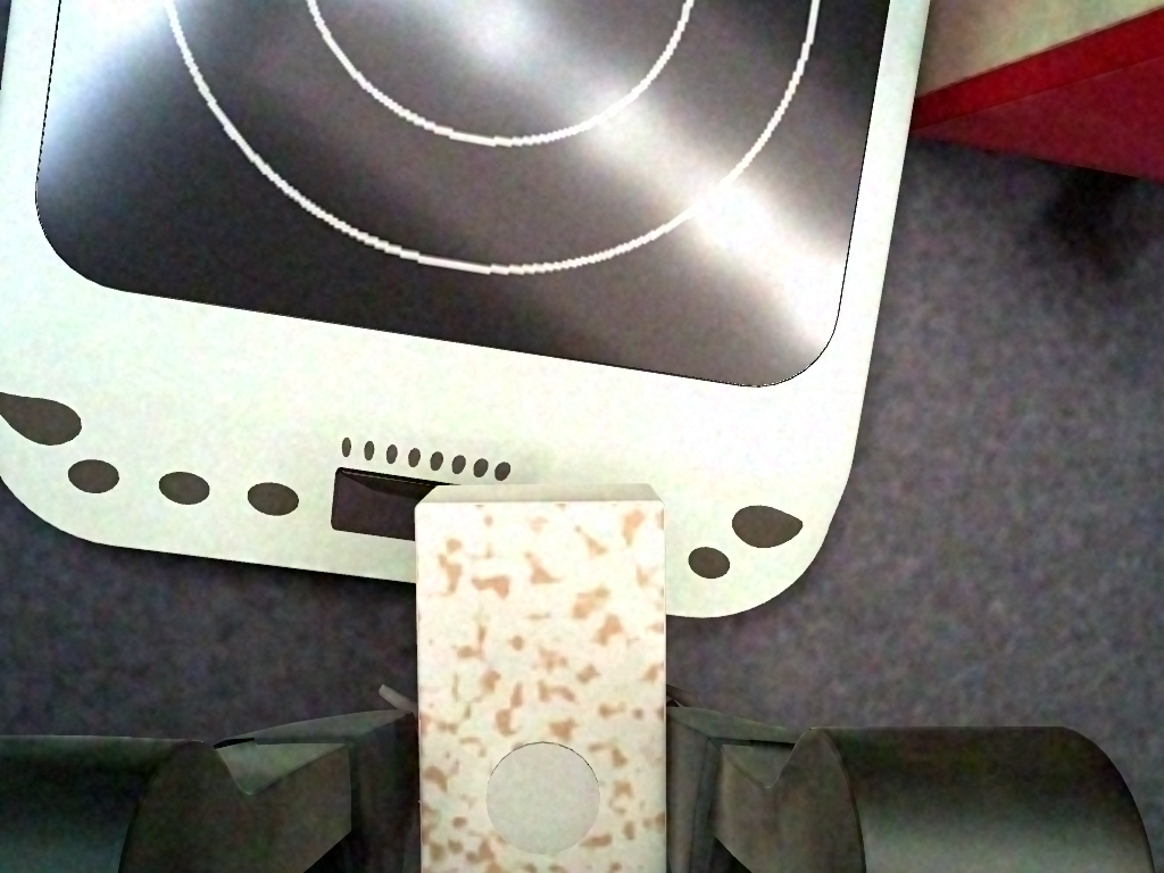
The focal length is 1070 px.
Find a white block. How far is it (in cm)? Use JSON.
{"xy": [525, 788], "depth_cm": 13.1}
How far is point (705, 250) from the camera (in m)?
0.173
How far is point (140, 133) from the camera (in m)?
0.162
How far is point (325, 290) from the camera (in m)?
0.167
